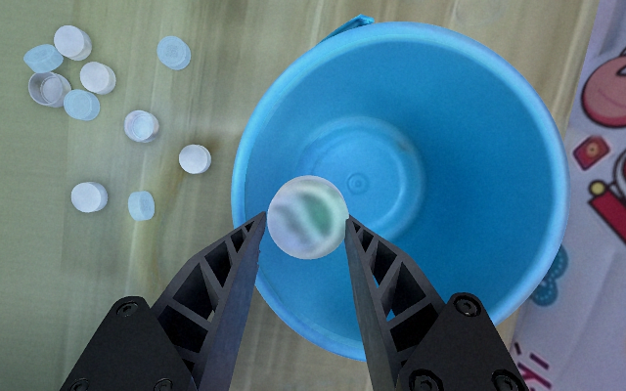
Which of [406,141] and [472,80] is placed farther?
[406,141]

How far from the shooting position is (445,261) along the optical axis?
278 mm

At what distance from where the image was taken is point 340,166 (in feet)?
1.198

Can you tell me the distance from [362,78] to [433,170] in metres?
0.150

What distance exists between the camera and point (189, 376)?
61mm

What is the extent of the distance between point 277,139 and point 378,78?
8.9 centimetres

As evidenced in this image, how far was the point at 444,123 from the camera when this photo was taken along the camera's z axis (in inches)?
10.82

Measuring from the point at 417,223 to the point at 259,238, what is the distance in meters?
0.275

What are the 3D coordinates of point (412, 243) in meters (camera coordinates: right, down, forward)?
(0.105, 0.051, 0.338)

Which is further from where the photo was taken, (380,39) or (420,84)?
(420,84)

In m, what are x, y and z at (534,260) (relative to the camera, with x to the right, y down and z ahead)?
(0.141, 0.041, 0.205)

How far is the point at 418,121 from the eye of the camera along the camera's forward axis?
0.307m

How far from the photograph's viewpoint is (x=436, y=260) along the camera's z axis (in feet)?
0.944

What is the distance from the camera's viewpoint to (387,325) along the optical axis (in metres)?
0.078

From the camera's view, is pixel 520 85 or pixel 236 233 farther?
pixel 520 85

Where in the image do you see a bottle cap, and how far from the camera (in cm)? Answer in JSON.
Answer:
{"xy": [300, 217], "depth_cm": 12.5}

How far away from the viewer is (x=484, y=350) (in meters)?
0.065

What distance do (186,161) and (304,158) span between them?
0.429 ft
